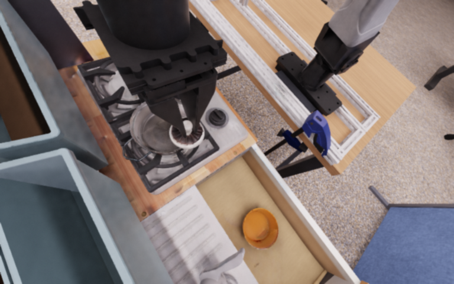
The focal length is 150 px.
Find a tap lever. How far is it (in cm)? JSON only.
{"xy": [207, 276], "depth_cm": 19.2}
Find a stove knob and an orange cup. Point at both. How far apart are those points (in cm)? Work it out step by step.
Stove knob: pixel (219, 119), depth: about 30.4 cm
Orange cup: pixel (253, 227), depth: about 35.6 cm
Offset in the image plane: about 25.4 cm
Depth offset = 35.6 - 30.4 = 5.2 cm
Distance = sqrt(offset in the image plane^2 + depth offset^2) = sqrt(25.4^2 + 5.2^2) = 25.9 cm
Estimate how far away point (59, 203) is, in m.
0.14
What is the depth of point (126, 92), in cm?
29.2
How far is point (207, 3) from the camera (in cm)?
44.3
